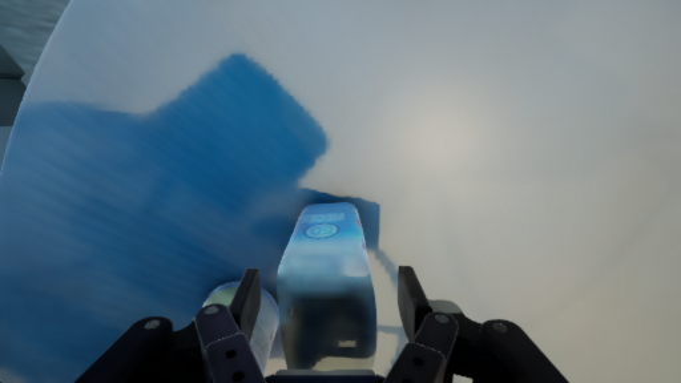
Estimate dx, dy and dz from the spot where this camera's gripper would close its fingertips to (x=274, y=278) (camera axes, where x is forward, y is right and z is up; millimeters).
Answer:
(64, -42, -18)

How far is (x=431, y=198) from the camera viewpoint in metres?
0.22

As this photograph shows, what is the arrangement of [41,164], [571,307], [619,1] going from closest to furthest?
[619,1], [41,164], [571,307]

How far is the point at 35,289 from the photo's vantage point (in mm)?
242

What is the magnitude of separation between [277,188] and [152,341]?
0.413 ft

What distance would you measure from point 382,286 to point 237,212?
0.12 m

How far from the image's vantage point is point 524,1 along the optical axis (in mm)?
192

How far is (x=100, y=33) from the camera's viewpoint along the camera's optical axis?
197mm

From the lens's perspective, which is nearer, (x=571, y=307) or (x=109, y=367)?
(x=109, y=367)

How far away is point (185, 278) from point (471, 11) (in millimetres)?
256

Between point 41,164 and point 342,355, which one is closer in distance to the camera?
point 342,355

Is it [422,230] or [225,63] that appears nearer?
[225,63]

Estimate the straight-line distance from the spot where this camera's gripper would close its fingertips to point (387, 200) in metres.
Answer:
0.07

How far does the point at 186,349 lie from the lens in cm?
11.4

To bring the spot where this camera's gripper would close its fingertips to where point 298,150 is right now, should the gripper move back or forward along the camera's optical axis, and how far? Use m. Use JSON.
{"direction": "forward", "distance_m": 0.040}

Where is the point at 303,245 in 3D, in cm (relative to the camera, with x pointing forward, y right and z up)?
(15.2, -1.7, -2.5)

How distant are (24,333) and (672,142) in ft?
1.56

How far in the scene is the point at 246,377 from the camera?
0.09 metres

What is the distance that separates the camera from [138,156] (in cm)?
21.6

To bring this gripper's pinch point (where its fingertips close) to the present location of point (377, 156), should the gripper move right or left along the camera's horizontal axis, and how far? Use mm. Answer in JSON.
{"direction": "right", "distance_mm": 29}

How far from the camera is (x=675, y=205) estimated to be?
224 mm

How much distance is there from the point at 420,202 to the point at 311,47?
121 mm

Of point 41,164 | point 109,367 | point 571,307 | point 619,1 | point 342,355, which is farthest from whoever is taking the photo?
point 571,307

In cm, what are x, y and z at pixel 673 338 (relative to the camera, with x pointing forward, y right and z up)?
(25.2, 25.3, -11.1)

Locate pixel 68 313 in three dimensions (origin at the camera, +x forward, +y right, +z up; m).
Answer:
(0.247, -0.203, -0.091)

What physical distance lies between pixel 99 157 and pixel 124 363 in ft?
0.55

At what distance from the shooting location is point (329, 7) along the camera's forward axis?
193 millimetres
